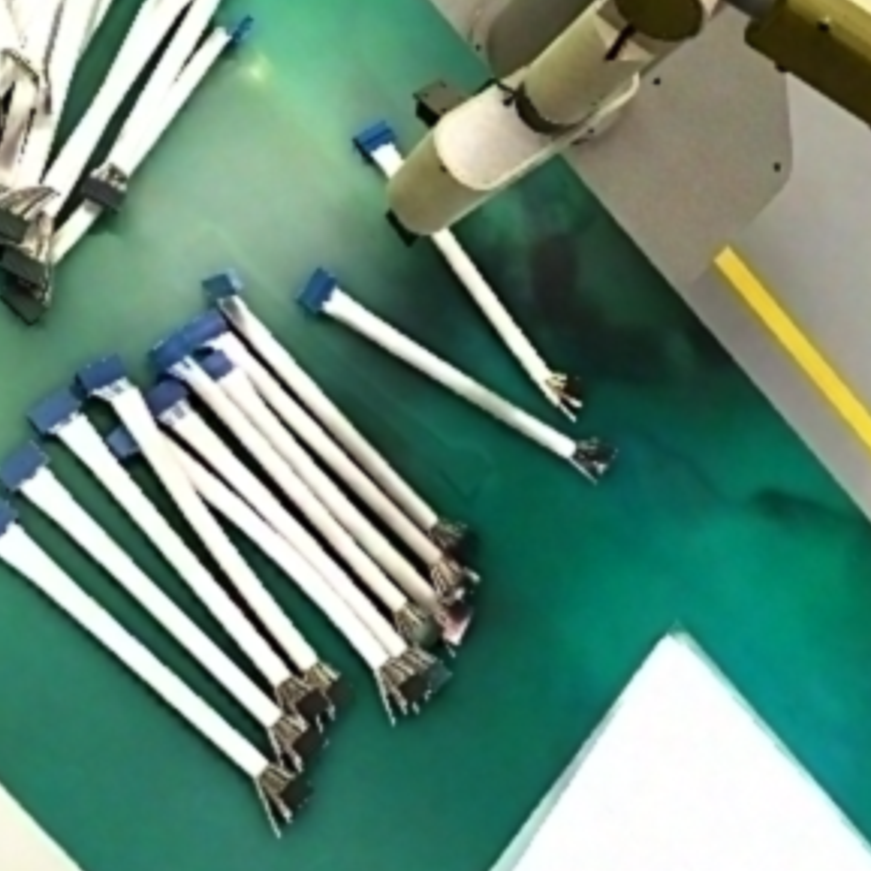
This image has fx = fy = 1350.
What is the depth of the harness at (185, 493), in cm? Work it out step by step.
Actual size ≈ 24.9 cm
Edges: (95, 364), (338, 710)
Size in pixels = √((338 - 95)² + (710 - 364)²) = 423 px
Distance = focal length · actual size / size in pixels = 1350 · 24.9 / 423 = 79.5 cm
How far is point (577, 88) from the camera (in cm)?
71.3
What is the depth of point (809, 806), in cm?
92.9
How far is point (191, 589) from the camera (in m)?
0.79
